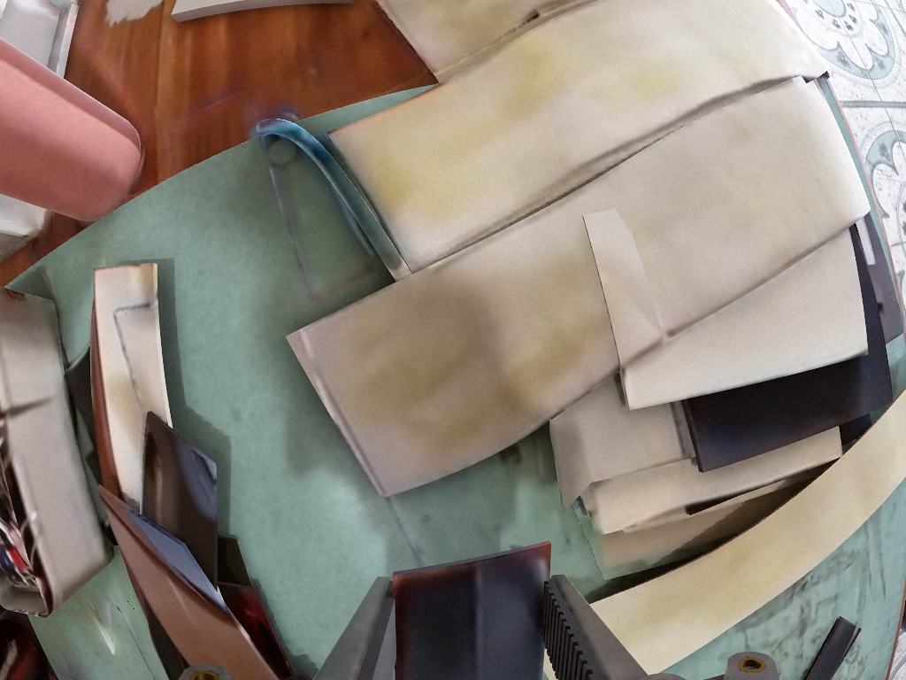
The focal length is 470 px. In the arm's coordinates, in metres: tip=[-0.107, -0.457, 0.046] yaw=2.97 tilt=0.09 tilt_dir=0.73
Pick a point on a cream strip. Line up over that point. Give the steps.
Cream strip: pixel (479, 360)
Where the gripper would land: (474, 535)
Error right in the image: about 0.002 m
Error up in the image: about 0.077 m
Image right, in the arm's axes = (cos(yaw), sin(yaw)) = (cos(2.97), sin(2.97)) = (-0.985, 0.171)
Image up, in the arm's axes = (-sin(yaw), cos(yaw)) = (-0.171, -0.985)
Move = error right * image right + error up * image up = 0.002 * (-0.985, 0.171) + 0.077 * (-0.171, -0.985) = (-0.015, -0.076) m
New position = tip + move = (-0.107, -0.457) + (-0.015, -0.076) = (-0.122, -0.533) m
Length of the move = sqrt((-0.015)^2 + (-0.076)^2) = 0.077 m
Already lined up (within 0.02 m)? 0.077 >= 0.02, so no
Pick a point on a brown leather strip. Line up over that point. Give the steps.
Brown leather strip: pixel (157, 554)
Where the gripper would land: (474, 535)
Error right in the image: about -0.146 m
Error up in the image: about -0.015 m
Image right, in the arm's axes = (cos(yaw), sin(yaw)) = (cos(2.97), sin(2.97)) = (-0.985, 0.171)
Image up, in the arm's axes = (-sin(yaw), cos(yaw)) = (-0.171, -0.985)
Move = error right * image right + error up * image up = -0.146 * (-0.985, 0.171) + (-0.015) * (-0.171, -0.985) = (0.146, -0.010) m
New position = tip + move = (-0.107, -0.457) + (0.146, -0.010) = (0.039, -0.467) m
Length of the move = sqrt(0.146^2 + (-0.010)^2) = 0.146 m
Already lined up (within 0.02 m)? 0.146 >= 0.02, so no
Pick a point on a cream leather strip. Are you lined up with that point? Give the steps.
Cream leather strip: pixel (758, 569)
Where the gripper would land: (474, 535)
Error right in the image: about 0.139 m
Error up in the image: about -0.025 m
Image right, in the arm's axes = (cos(yaw), sin(yaw)) = (cos(2.97), sin(2.97)) = (-0.985, 0.171)
Image up, in the arm's axes = (-sin(yaw), cos(yaw)) = (-0.171, -0.985)
Move = error right * image right + error up * image up = 0.139 * (-0.985, 0.171) + (-0.025) * (-0.171, -0.985) = (-0.133, 0.048) m
New position = tip + move = (-0.107, -0.457) + (-0.133, 0.048) = (-0.240, -0.409) m
Length of the move = sqrt((-0.133)^2 + 0.048^2) = 0.141 m
Lined up (within 0.02 m)? 0.141 >= 0.02, so no
